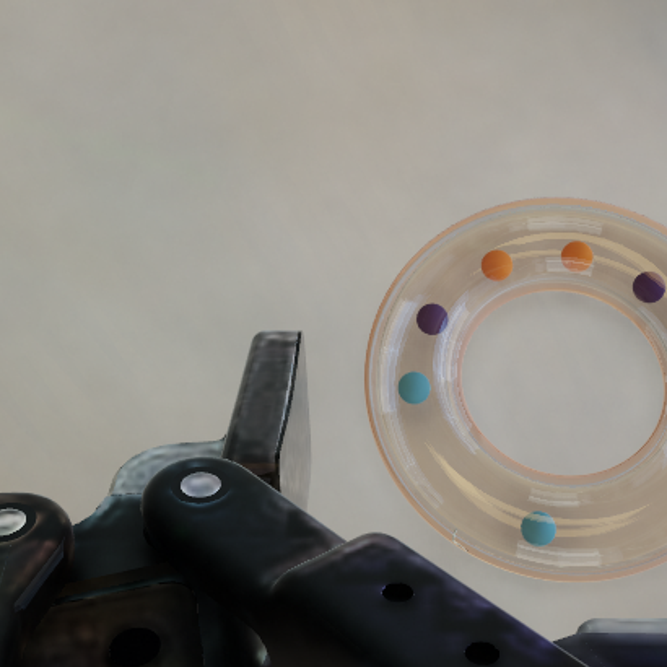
I need to know which of the spot at pixel (335, 500) and the spot at pixel (228, 2) is farther from the camera.
Answer:
spot at pixel (228, 2)
How much farther away does the clear ring near (492, 270) sit than the spot at pixel (254, 352)? (Unit: centimetres) No need to be exact. Just the number.
Answer:
10
How far are the spot at pixel (7, 225) and the clear ring near (492, 270) from each other? (Unit: centimetres) No need to be exact. Just the number.
Answer:
12
hey which is further back, the spot at pixel (482, 619) or the spot at pixel (204, 200)
Answer:
spot at pixel (204, 200)
